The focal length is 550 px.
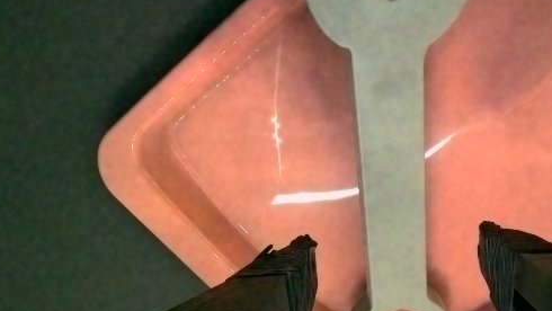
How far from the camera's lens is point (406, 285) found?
0.183 m

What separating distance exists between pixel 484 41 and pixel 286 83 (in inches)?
2.37

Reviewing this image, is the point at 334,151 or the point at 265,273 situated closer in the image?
the point at 265,273

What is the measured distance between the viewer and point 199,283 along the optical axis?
0.704 feet

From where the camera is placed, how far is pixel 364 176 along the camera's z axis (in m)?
0.161

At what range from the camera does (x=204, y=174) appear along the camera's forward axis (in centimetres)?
18.9

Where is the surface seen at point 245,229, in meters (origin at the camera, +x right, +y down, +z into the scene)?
(-0.010, 0.026, 0.197)

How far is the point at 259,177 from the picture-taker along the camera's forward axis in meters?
0.186

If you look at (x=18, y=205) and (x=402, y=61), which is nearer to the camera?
(x=402, y=61)

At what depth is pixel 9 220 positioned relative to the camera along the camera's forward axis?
21.0 cm

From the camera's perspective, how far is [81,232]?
20.9 centimetres

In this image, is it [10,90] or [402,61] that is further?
[10,90]

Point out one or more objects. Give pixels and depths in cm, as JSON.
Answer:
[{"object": "toy wrench", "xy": [384, 150], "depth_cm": 15.7}]

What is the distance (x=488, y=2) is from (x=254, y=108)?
0.076 meters

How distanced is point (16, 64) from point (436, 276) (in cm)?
15.4

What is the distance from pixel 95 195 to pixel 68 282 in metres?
0.043

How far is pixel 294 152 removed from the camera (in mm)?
180

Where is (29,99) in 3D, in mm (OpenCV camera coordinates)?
(-73, -16, 187)
